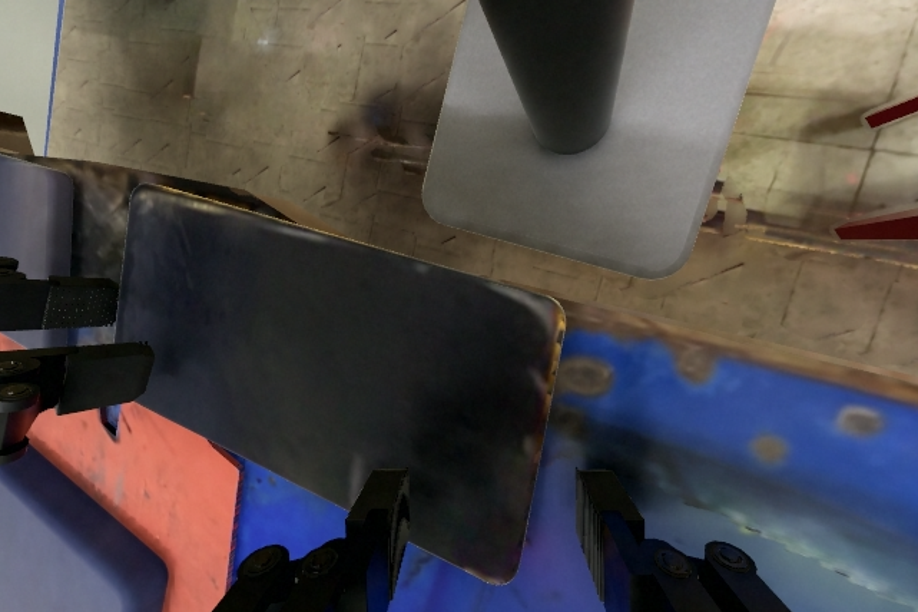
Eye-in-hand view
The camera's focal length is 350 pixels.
the black phone @ (221, 304) fingertip range (cm) = 10.3
fingertips to the spot at (135, 242) (cm) = left 12.8, up 6.5, forward 4.1
